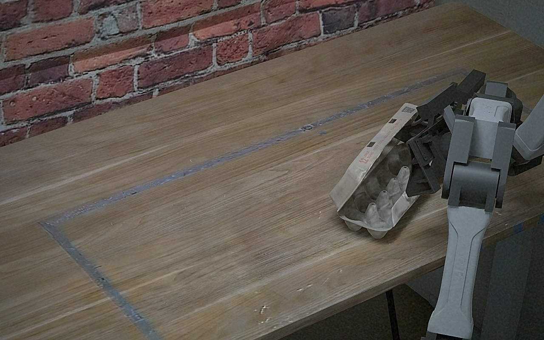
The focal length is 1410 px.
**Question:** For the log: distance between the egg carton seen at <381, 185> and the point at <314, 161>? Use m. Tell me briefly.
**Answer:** Around 0.15 m, point to point.

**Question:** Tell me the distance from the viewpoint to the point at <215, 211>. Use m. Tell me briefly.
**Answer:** I'd estimate 2.59 m.

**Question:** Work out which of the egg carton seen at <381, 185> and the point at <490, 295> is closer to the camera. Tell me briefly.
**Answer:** Closer: the egg carton seen at <381, 185>

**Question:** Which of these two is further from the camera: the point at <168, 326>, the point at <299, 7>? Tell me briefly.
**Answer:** My answer is the point at <299, 7>.

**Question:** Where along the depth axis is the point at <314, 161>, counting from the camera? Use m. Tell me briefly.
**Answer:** The camera is 2.74 m from the point at <314, 161>.

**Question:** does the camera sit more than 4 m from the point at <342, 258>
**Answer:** No.

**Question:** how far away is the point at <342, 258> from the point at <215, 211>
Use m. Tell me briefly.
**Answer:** About 0.26 m, straight-line.

